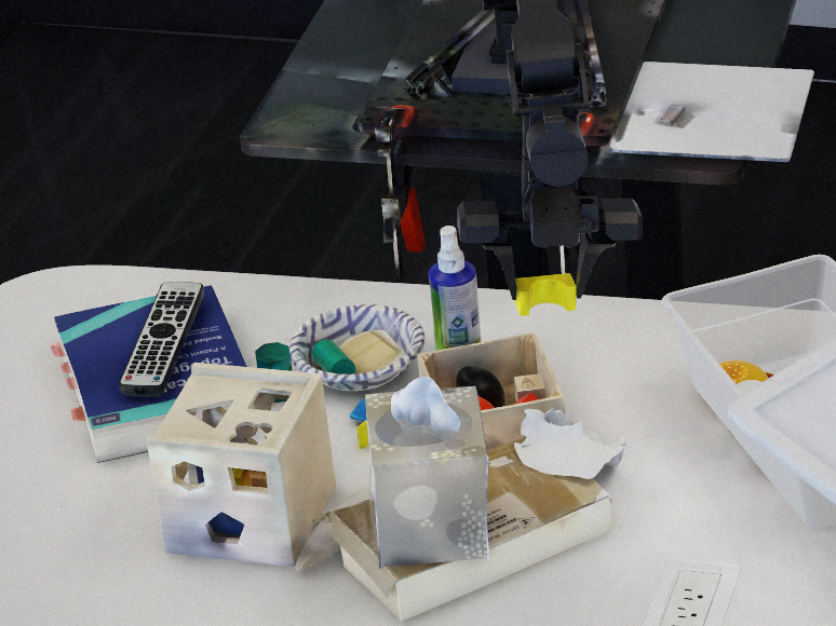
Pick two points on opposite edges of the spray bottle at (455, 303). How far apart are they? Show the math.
Real size ~ 5.0 cm
Endpoints: (432, 306), (478, 302)
Size in pixels = sqrt((478 - 432)**2 + (306 - 302)**2) = 46 px
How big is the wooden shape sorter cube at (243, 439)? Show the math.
Real size ~ 19.8 cm
Endpoints: (232, 560), (250, 367)
Size in pixels = sqrt((250 - 232)**2 + (560 - 367)**2) = 194 px
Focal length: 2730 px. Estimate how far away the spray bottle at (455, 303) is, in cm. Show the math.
Depth = focal length * real size / size in pixels = 2730 * 5.0 / 46 = 296.7 cm
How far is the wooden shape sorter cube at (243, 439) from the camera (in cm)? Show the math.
Depth = focal length * real size / size in pixels = 2730 * 19.8 / 194 = 278.6 cm
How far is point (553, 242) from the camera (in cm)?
273.2
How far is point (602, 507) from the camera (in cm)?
274.2
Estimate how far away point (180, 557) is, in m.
2.771
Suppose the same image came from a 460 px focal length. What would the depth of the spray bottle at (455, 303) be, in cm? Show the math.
Depth = focal length * real size / size in pixels = 460 * 5.0 / 46 = 50.0 cm
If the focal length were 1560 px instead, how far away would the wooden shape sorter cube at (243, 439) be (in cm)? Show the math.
Depth = focal length * real size / size in pixels = 1560 * 19.8 / 194 = 159.2 cm
